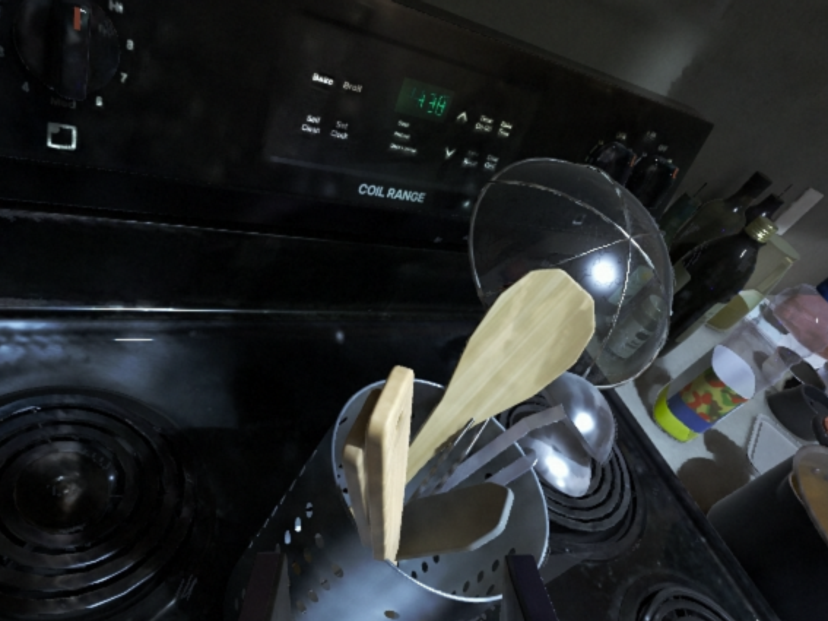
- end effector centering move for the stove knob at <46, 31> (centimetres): 17.5 to the left; 15.0 up
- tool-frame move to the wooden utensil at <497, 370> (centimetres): 5.9 to the right; 2.0 down; 18.2 forward
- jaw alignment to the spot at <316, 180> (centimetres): 5.2 to the left; 7.0 up
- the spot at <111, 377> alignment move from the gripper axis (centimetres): 21.1 to the left; 7.3 down
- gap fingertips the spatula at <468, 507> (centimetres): 12.3
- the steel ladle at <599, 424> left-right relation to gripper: right
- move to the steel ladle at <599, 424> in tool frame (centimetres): 11.3 to the right; 4.4 down; 16.6 forward
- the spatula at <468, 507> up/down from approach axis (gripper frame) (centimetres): 5.4 down
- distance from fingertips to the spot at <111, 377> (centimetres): 37.4
